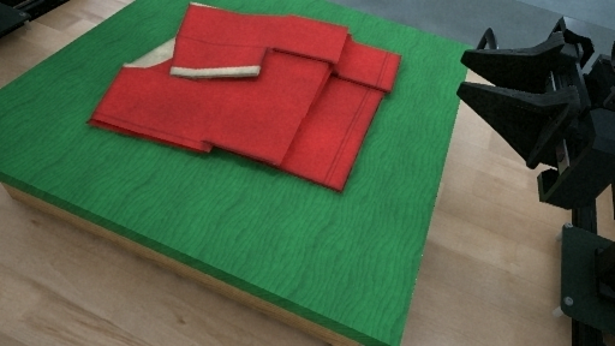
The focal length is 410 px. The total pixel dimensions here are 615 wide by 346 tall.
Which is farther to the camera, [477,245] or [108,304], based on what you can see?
[477,245]

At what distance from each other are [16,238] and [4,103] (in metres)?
0.136

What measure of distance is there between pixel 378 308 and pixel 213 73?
0.961 feet

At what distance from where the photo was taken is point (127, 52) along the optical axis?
473mm

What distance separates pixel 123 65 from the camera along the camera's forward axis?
0.445 meters

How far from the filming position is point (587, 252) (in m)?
0.465

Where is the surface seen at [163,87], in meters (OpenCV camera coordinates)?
(-0.150, -0.090, 0.429)

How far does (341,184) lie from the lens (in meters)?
0.378

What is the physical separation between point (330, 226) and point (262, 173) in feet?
0.269

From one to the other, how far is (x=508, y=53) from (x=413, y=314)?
26.2 centimetres

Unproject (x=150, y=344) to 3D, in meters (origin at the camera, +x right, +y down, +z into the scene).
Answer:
(-0.142, 0.155, 0.373)

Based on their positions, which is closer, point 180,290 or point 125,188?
point 125,188

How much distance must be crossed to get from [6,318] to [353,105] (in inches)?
15.44

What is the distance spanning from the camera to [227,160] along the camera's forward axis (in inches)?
15.22

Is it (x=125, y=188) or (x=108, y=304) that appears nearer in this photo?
(x=125, y=188)

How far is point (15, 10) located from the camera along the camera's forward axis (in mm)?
635

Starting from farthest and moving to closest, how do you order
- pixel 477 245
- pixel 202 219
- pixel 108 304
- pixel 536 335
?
pixel 477 245 → pixel 536 335 → pixel 108 304 → pixel 202 219

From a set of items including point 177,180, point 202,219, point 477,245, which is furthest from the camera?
point 477,245

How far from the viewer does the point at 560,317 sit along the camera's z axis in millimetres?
436

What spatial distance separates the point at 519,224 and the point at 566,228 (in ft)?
0.162

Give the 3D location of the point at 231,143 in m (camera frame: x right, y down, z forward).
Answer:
(-0.071, -0.027, 0.383)

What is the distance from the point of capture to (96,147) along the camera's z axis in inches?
14.91

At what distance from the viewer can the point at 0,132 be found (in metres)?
0.376
